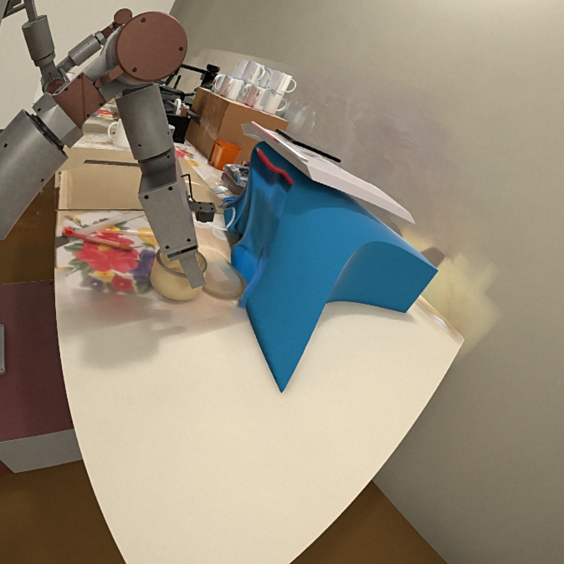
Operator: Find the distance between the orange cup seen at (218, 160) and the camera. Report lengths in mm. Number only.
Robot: 1052
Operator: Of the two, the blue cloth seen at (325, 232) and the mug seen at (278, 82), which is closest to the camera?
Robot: blue cloth
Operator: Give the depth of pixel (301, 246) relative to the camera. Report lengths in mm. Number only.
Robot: 550
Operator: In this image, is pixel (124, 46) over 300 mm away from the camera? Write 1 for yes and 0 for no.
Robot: 0
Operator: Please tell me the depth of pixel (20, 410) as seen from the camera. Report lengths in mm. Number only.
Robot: 527
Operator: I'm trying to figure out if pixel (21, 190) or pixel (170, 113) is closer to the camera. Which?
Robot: pixel (21, 190)
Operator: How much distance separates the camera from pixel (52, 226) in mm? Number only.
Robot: 1508
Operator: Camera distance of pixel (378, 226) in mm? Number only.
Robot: 649
